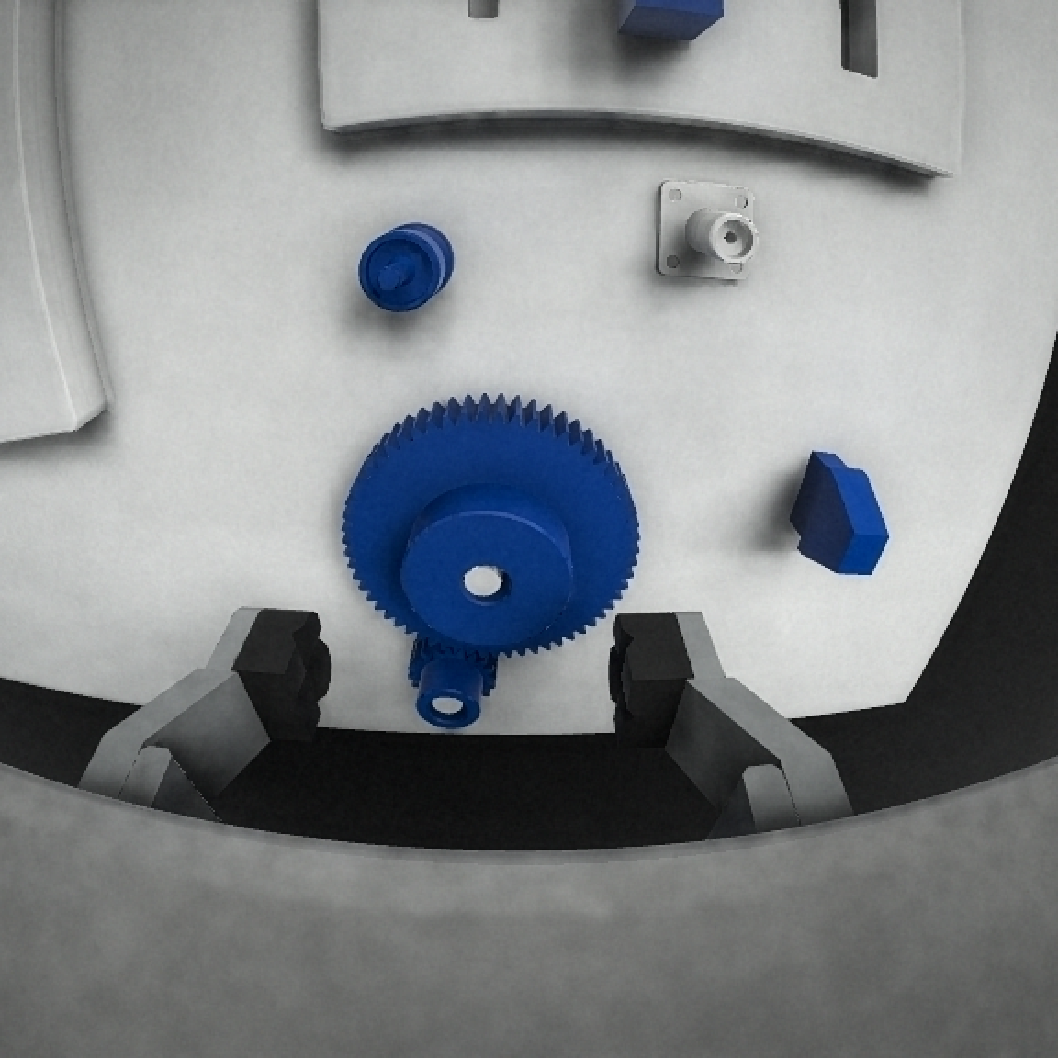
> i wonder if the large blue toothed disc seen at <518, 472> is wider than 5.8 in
nope
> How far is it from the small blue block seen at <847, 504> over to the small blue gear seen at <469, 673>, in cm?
9.2
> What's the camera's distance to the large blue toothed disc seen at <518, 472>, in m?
0.108
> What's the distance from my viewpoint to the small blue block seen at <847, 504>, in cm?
9.9
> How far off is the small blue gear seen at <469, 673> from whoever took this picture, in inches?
5.2
